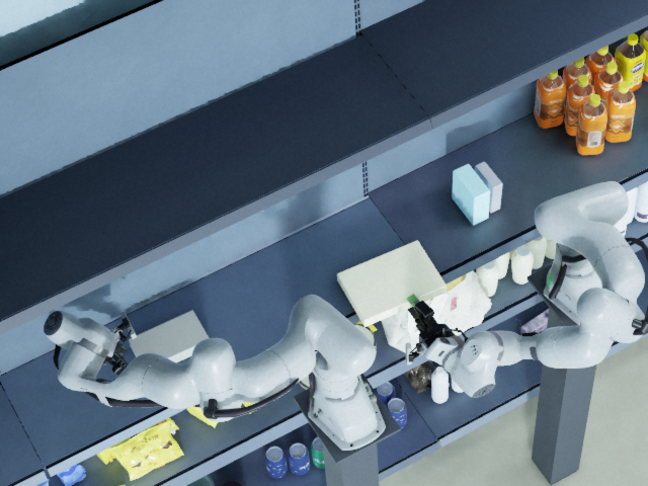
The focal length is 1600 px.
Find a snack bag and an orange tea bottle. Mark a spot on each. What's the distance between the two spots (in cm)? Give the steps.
Snack bag: at (160, 447), depth ≈ 462.7 cm
Orange tea bottle: at (594, 131), depth ≈ 468.3 cm
Offset across the image ≈ 156.8 cm
Depth offset = 468.3 − 462.7 = 5.6 cm
Total distance = √(offset across the image² + depth offset²) = √(156.8² + 5.6²) = 156.9 cm
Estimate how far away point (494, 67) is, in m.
4.076
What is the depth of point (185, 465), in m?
4.668
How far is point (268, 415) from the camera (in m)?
4.751
